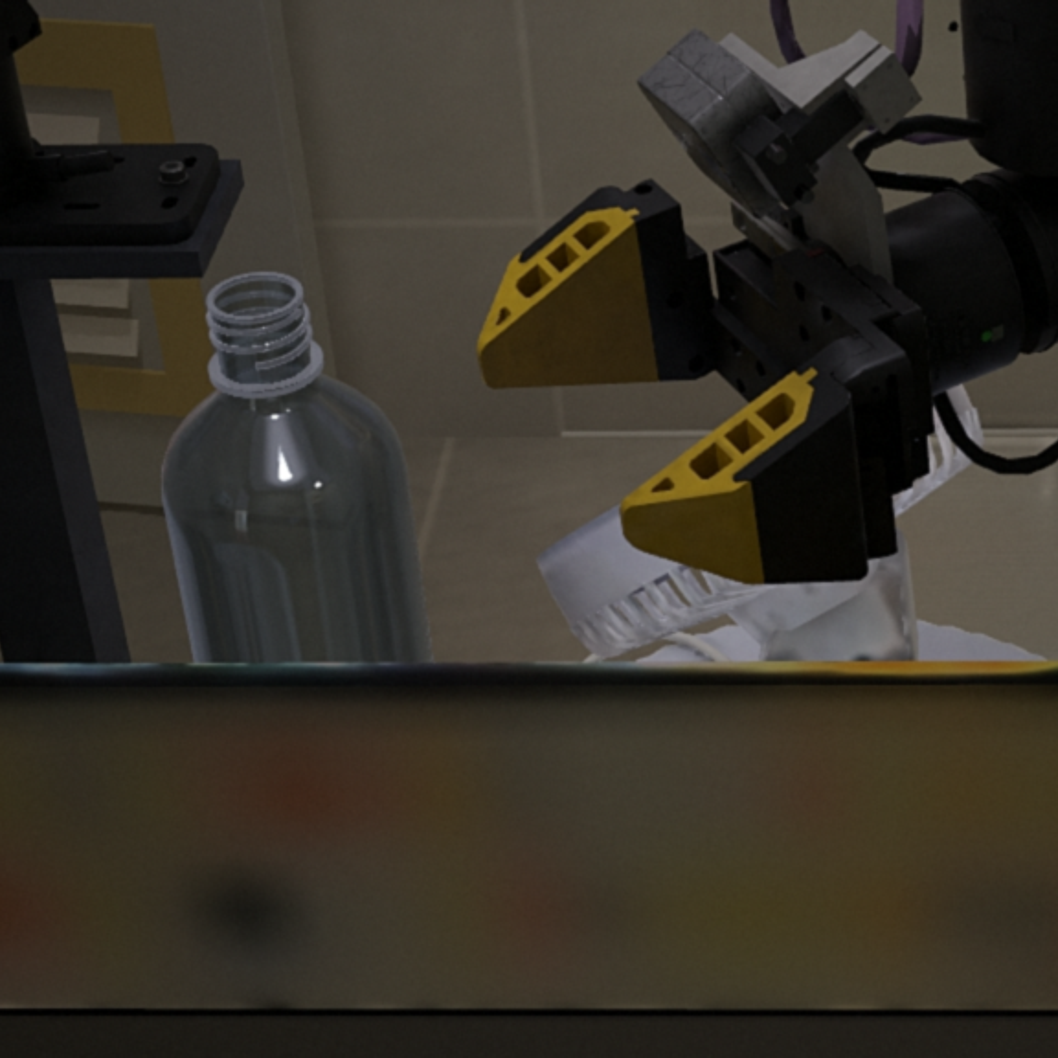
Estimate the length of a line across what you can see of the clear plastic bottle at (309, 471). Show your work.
Actual size ≈ 6.5 cm
Endpoints: (161, 492), (405, 458)
Size in pixels = √((405 − 161)² + (492 − 458)²) = 246 px
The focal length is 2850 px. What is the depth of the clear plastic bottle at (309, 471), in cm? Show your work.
Depth = focal length × actual size ÷ size in pixels = 2850 × 6.5 ÷ 246 = 75.3 cm
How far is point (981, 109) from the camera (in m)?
0.84
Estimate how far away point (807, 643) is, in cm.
130.0
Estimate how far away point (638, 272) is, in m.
0.87
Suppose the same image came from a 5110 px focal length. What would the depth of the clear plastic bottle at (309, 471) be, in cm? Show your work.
Depth = focal length × actual size ÷ size in pixels = 5110 × 6.5 ÷ 246 = 135.0 cm
